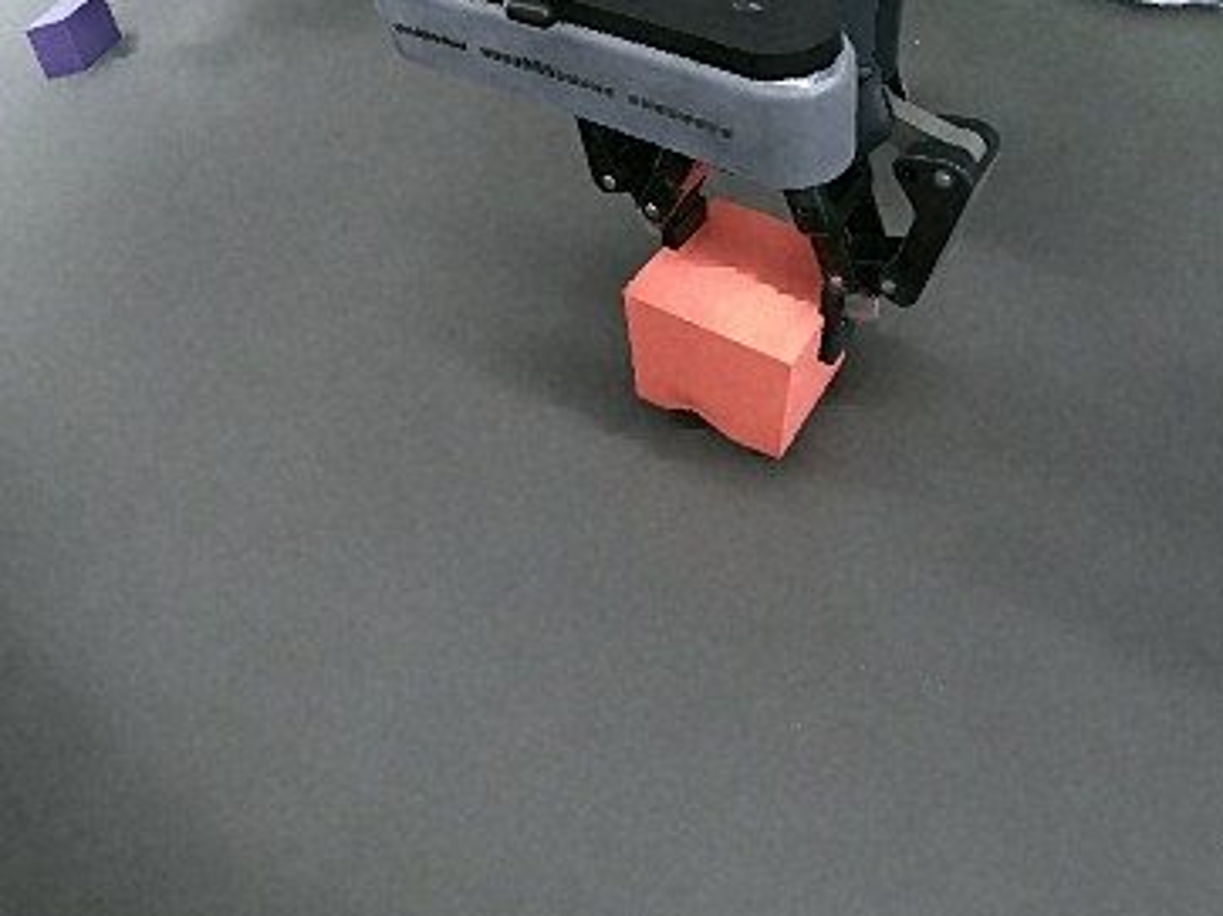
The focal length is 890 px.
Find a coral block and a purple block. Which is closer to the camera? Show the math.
Coral block: pixel (697, 305), depth ≈ 29.9 cm
Purple block: pixel (55, 45), depth ≈ 62.4 cm
Depths: 29.9 < 62.4
Closer: coral block
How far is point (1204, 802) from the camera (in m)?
0.24
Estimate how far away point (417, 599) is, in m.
0.30
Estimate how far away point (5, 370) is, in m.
0.40
